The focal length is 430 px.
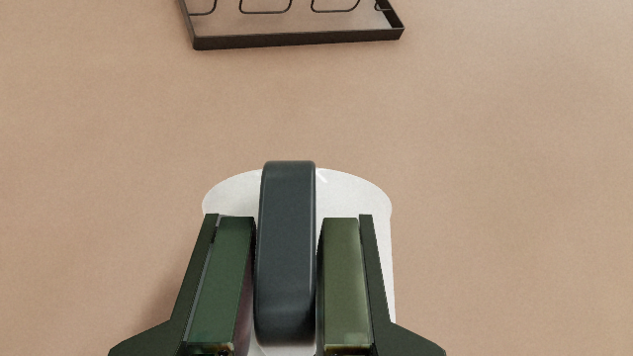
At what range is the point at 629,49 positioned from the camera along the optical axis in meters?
0.606

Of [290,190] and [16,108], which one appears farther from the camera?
[16,108]

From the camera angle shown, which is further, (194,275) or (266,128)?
(266,128)

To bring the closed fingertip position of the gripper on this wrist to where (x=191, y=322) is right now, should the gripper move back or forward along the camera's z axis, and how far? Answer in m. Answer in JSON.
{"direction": "back", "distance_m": 0.038}

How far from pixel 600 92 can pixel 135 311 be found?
0.561 meters

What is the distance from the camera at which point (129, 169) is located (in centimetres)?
31.4

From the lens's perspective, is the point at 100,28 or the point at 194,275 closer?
the point at 194,275

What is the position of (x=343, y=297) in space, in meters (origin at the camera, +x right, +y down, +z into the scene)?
(0.007, 0.030, 0.110)

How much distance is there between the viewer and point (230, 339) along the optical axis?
0.328ft

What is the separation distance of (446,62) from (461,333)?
11.62 inches

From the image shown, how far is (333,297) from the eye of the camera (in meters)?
0.110

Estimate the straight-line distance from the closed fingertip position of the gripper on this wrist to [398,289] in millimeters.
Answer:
200

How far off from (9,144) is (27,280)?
4.01 inches

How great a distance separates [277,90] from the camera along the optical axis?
1.286ft

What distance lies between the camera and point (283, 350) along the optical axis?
5.13 inches

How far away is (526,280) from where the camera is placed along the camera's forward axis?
353 millimetres

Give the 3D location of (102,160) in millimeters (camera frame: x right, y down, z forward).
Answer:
(-154, -12, 312)

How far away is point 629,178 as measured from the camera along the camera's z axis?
457 mm

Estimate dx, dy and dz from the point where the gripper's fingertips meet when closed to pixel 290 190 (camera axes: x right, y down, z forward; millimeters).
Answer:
(1, -16, -11)

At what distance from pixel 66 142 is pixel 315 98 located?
205mm

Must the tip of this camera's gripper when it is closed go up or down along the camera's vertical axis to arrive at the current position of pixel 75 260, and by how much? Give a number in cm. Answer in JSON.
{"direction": "down", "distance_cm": 3.2}

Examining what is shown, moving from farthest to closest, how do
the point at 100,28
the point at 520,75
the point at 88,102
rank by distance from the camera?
1. the point at 520,75
2. the point at 100,28
3. the point at 88,102

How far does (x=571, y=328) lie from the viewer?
0.340m

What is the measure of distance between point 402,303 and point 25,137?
29.3cm

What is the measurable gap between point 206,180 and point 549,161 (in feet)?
1.110

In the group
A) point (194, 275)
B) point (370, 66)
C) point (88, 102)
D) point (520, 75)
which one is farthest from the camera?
point (520, 75)

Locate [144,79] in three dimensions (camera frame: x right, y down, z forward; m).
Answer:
(-0.143, -0.082, 0.360)
